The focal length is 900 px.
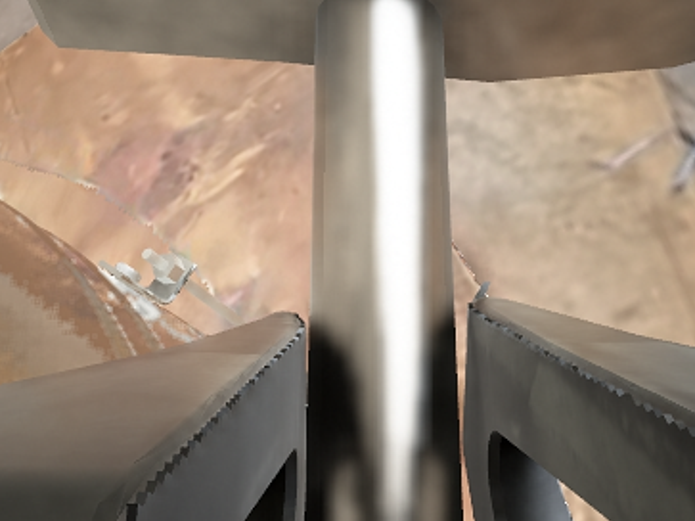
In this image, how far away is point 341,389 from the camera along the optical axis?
0.283 feet

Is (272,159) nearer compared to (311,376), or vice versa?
(311,376)

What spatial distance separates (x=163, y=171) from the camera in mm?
537

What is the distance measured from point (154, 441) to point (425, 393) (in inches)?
2.10

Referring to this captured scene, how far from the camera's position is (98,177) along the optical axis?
56.0cm

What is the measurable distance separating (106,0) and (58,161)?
499 mm

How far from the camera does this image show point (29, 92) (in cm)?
62.9

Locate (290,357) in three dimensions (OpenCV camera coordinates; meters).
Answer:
(-0.005, 0.008, 0.073)

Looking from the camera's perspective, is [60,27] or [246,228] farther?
[246,228]

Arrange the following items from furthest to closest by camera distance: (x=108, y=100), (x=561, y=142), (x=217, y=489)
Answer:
(x=108, y=100), (x=561, y=142), (x=217, y=489)

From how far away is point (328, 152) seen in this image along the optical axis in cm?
9.8

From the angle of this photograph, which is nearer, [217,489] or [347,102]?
[217,489]

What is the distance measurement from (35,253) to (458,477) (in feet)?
0.591

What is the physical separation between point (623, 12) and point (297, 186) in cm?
38.5

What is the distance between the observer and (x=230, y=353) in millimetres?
63

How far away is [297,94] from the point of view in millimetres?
517

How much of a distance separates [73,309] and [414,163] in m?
0.155

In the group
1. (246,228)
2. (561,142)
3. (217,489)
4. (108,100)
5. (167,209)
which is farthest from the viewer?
(108,100)

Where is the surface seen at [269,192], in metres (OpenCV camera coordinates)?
(-0.043, -0.037, 0.494)

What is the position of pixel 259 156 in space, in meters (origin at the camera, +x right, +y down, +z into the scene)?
(-0.050, -0.059, 0.509)

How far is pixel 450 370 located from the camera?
0.090 meters

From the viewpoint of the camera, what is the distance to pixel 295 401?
0.079m
